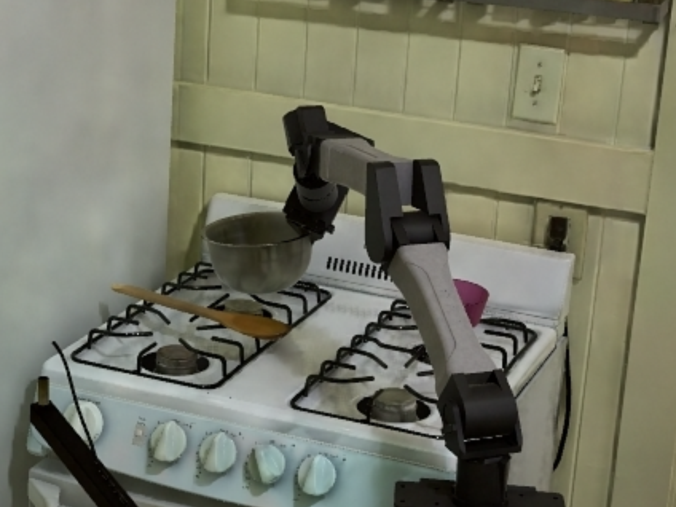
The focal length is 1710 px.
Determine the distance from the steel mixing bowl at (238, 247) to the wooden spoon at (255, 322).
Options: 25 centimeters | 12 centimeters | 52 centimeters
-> 12 centimeters
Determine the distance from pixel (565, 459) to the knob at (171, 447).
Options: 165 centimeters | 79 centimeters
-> 79 centimeters
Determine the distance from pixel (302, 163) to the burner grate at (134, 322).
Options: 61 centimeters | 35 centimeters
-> 35 centimeters
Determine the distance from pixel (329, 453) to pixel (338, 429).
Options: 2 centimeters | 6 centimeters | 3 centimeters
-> 3 centimeters
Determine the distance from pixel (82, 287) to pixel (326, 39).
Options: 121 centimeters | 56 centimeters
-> 56 centimeters
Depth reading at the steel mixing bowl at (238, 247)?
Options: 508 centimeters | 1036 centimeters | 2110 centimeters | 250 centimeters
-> 250 centimeters
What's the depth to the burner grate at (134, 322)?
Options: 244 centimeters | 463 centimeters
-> 244 centimeters
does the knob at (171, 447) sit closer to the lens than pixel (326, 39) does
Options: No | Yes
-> Yes
